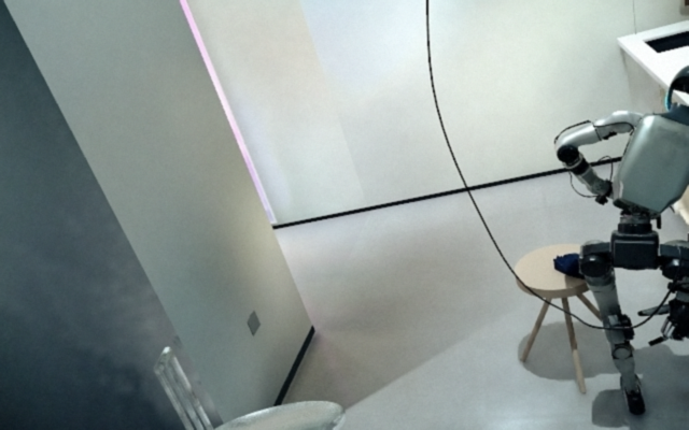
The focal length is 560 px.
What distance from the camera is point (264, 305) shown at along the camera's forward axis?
2761 millimetres

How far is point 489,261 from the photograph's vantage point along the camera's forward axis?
3.314 meters

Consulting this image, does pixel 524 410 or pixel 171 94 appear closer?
pixel 524 410

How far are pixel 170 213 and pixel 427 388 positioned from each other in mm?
1352

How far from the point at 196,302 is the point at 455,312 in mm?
1384

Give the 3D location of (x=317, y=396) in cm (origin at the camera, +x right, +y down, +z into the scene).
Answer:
(-13.2, 87.6, 270.5)

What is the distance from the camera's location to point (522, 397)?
2.289 meters

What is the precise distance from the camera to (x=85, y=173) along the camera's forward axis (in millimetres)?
1897

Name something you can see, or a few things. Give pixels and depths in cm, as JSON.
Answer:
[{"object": "chair", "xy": [294, 415], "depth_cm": 216.1}]

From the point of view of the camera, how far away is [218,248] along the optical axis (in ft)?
8.143

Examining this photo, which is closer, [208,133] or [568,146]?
[568,146]

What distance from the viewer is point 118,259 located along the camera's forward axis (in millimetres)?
2036

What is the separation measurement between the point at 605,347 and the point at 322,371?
1.337 m

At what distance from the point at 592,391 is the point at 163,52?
222.9 centimetres

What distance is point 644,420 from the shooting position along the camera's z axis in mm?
2009

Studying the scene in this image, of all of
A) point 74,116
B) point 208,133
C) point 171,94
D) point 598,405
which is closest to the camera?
point 74,116

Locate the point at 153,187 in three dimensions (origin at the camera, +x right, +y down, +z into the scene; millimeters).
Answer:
(-735, -106, 2156)

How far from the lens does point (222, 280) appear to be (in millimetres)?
2470
